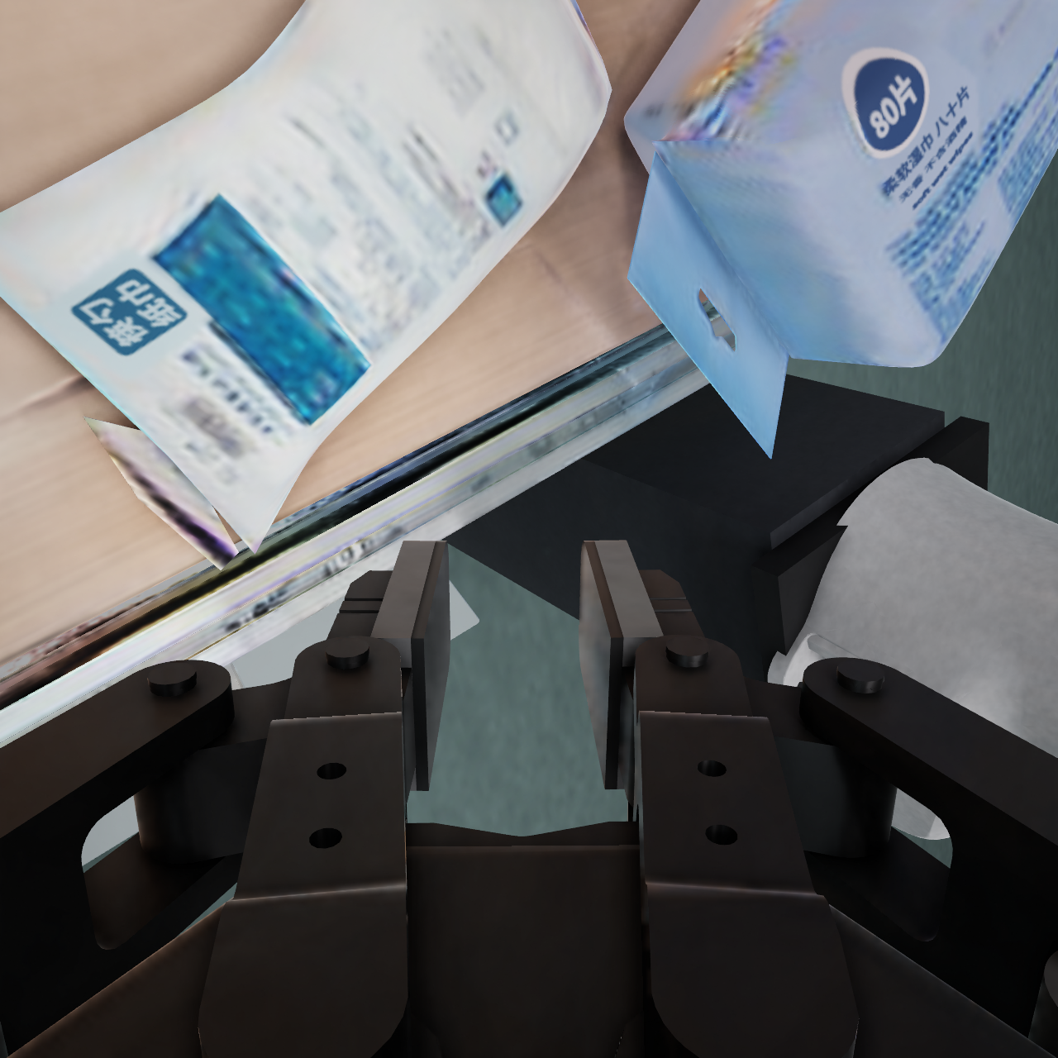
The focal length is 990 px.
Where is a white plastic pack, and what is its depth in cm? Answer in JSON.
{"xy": [274, 235], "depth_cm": 24.6}
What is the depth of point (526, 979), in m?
0.07
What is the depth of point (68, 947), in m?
0.09
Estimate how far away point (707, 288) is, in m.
0.33
